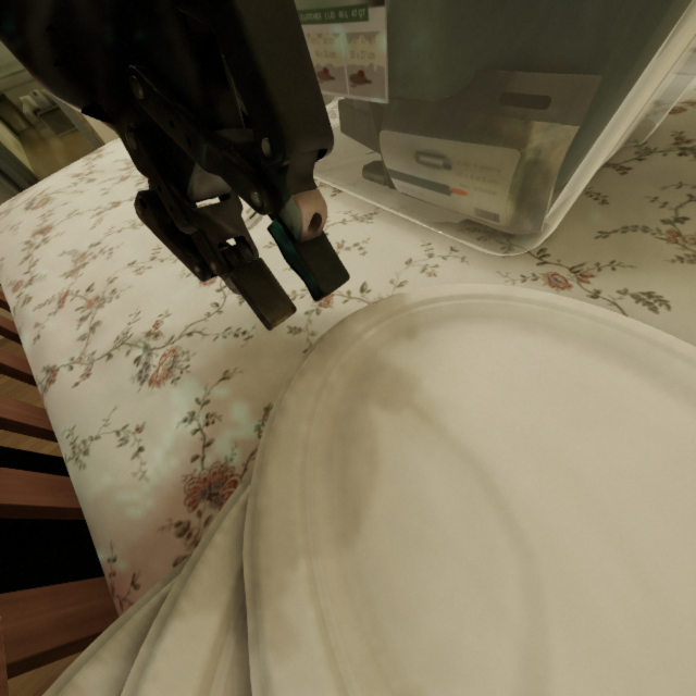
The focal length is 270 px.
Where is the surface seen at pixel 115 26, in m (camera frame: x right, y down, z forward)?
(-0.082, -0.114, 0.096)

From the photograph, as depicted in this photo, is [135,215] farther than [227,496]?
Yes

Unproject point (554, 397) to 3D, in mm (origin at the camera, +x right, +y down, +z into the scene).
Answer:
(106, 25, 140)

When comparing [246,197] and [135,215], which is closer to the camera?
[246,197]

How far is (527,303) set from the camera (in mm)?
183

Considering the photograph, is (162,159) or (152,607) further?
(162,159)

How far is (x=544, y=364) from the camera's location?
0.514 ft

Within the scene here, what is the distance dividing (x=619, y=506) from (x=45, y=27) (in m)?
0.26

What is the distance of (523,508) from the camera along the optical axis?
0.332ft

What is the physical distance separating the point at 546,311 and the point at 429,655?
0.609 feet

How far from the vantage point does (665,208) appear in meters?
0.25

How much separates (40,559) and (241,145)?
38.2cm

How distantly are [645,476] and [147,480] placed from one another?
0.28 meters

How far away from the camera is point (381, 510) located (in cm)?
9.9

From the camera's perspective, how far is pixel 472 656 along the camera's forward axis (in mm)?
73

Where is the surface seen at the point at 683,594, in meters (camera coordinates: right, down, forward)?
(0.105, 0.077, 0.085)

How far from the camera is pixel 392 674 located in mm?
69

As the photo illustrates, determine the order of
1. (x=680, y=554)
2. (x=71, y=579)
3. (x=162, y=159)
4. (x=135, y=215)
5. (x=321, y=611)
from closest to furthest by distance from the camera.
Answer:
(x=321, y=611) → (x=680, y=554) → (x=162, y=159) → (x=71, y=579) → (x=135, y=215)

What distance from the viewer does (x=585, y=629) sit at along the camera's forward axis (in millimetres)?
78

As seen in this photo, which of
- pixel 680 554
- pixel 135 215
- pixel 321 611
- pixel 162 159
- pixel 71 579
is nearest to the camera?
pixel 321 611

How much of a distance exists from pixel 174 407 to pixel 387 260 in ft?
0.76

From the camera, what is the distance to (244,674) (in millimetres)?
69

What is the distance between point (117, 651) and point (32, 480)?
23.3 centimetres
